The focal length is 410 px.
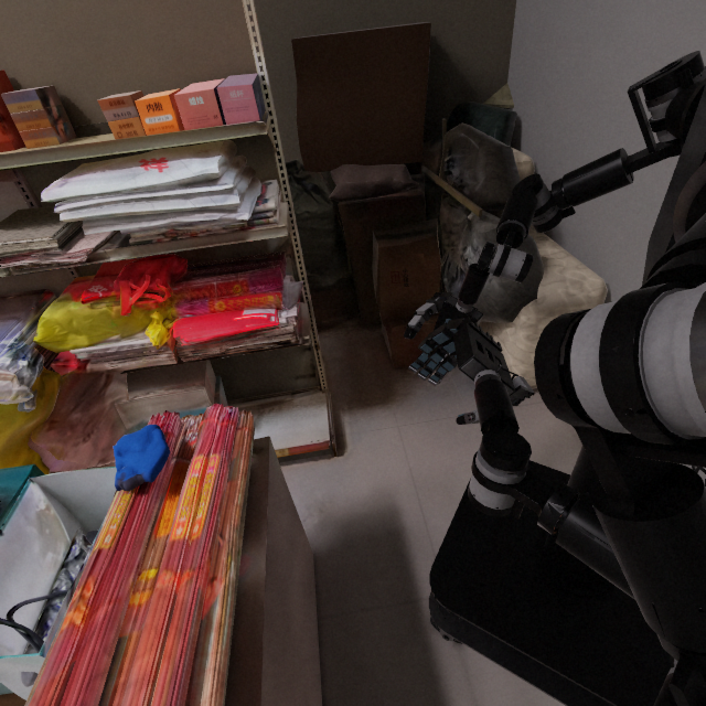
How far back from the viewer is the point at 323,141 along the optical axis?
7.503 ft

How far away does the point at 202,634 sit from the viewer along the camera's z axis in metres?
0.701

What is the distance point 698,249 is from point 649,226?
1.629 m

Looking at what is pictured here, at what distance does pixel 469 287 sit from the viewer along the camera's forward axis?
0.979 metres

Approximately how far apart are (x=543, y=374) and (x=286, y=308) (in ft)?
4.368

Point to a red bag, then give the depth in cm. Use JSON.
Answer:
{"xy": [134, 276], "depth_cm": 143.7}

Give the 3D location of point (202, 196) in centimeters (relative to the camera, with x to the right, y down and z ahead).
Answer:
(-43.9, -45.5, 119.3)

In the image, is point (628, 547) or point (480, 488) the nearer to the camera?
point (628, 547)

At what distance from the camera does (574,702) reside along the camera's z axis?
1.038m

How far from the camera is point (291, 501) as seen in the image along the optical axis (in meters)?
1.374

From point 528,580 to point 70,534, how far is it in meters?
1.286

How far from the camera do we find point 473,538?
121.1 centimetres

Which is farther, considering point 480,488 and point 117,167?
point 117,167

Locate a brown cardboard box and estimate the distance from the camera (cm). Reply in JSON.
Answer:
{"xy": [412, 254], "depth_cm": 209.0}

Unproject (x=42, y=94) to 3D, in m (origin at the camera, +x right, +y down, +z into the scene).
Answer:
(-0.916, -0.763, 1.206)

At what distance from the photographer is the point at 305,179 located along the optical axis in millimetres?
2356

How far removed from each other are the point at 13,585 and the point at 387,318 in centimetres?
180.6

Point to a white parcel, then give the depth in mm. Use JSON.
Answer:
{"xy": [178, 167], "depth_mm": 1169}

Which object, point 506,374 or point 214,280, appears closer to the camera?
point 506,374

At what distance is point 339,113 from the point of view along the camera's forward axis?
2.211 m
